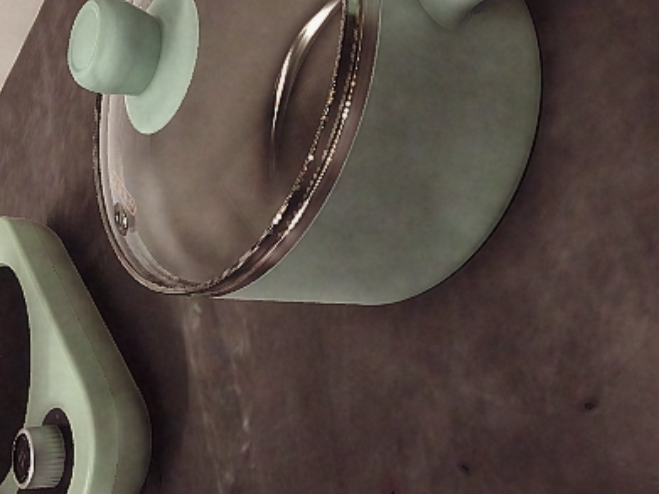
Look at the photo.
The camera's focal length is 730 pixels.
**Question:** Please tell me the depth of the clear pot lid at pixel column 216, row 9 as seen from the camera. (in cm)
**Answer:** About 22.0 cm.

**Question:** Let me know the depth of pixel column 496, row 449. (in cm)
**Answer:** About 25.8 cm.

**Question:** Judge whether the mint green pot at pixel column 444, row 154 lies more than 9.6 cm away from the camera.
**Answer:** Yes.

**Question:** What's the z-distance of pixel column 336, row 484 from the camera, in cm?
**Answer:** About 31.4 cm.

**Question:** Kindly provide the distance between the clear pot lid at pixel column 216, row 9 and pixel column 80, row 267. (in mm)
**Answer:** About 361 mm.

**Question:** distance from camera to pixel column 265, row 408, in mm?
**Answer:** About 355 mm.

